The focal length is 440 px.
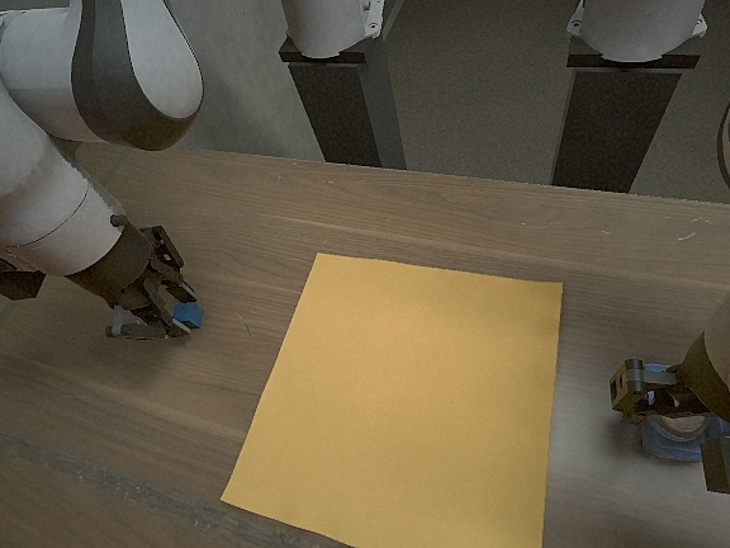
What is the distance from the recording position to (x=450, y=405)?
440 millimetres

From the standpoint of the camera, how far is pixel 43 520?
0.47 m

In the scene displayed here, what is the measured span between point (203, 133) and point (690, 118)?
5.749 ft

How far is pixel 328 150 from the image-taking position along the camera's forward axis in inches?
38.82

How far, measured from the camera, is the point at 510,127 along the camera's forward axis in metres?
1.80

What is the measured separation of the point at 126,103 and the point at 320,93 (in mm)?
602

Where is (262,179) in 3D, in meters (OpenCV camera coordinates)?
(-0.155, -0.144, 0.671)

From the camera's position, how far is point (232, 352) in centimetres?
52.8

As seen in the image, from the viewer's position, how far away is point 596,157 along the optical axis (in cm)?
77.5

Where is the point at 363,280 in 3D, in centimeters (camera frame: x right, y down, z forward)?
(-0.2, 0.9, 53.9)

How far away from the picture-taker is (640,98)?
0.66m

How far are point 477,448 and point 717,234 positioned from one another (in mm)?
359

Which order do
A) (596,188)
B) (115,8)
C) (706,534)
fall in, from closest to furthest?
(115,8) < (706,534) < (596,188)

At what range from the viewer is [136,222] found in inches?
26.80

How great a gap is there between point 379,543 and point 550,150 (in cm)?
165.4

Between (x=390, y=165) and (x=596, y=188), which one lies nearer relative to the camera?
(x=596, y=188)

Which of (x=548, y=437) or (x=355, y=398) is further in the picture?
(x=355, y=398)
